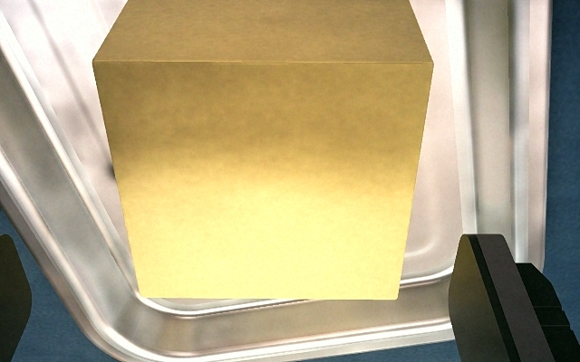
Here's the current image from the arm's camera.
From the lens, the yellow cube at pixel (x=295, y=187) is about 14.3 centimetres away.
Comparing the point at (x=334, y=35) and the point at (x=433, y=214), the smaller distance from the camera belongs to the point at (x=334, y=35).
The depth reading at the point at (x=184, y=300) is 27.0 centimetres.
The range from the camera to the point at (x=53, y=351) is 29.5 centimetres.
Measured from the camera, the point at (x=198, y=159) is 13.9 centimetres away.
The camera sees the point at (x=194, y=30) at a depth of 13.6 centimetres.
